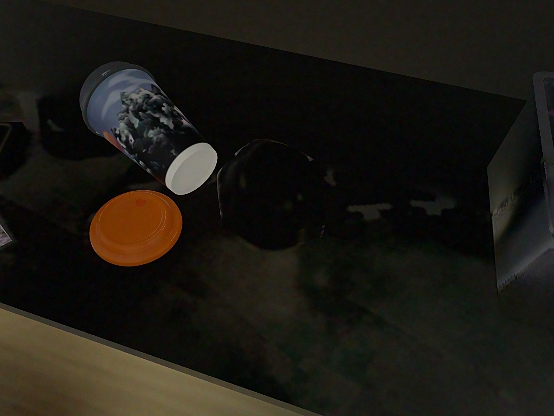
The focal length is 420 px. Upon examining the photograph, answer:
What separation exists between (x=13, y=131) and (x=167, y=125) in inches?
8.11

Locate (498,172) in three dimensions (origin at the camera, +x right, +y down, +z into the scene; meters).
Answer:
(0.234, -0.037, 0.449)

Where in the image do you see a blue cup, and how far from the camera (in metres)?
[128, 120], 0.424 metres

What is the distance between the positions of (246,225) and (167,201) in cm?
9.4

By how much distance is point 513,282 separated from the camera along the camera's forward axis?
361 mm

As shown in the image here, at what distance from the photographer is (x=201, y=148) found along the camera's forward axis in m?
0.417

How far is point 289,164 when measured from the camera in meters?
0.401

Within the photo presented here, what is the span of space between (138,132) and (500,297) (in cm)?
37.4

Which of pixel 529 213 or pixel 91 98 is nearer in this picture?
pixel 529 213

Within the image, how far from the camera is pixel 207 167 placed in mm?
458

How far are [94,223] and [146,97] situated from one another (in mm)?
137

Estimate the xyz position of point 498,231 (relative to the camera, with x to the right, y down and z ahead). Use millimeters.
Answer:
(218, 23, 418)

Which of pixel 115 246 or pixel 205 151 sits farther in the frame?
pixel 205 151

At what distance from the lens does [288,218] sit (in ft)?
1.320

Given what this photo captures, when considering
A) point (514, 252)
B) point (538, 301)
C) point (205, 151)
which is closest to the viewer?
point (538, 301)

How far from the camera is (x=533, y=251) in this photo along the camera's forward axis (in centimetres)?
33.2

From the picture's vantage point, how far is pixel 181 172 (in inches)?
16.85

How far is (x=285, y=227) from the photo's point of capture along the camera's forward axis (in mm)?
405

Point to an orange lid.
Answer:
(158, 222)
